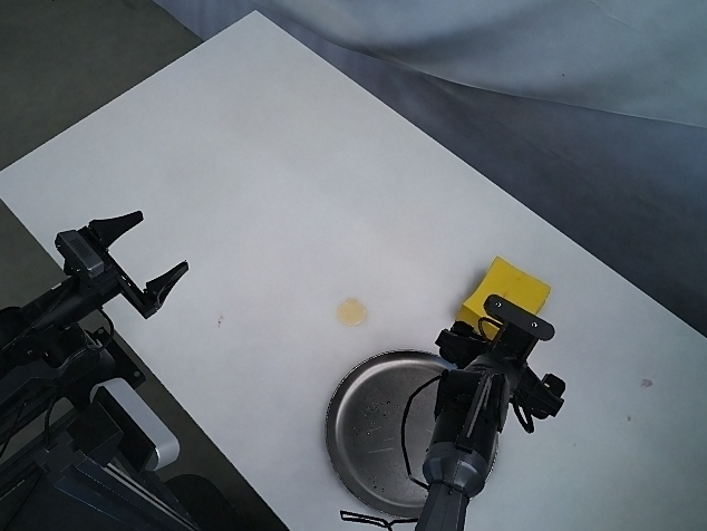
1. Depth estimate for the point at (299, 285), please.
Approximately 44.7 inches.
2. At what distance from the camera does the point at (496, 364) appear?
Approximately 27.8 inches.
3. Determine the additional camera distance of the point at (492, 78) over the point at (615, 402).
Approximately 15.2 inches.
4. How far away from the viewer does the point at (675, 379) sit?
Approximately 41.6 inches.
